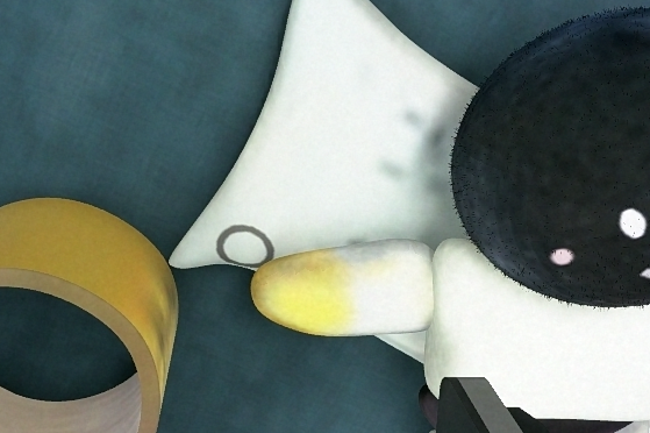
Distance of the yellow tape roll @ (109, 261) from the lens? 8 inches or so.
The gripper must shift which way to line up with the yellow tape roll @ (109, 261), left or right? For the yellow tape roll @ (109, 261), it's left.
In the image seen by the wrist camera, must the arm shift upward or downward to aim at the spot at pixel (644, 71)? Up, in its own frame.
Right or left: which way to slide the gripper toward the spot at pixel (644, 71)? Right, no doubt.
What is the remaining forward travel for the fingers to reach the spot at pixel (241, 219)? About 4 inches.
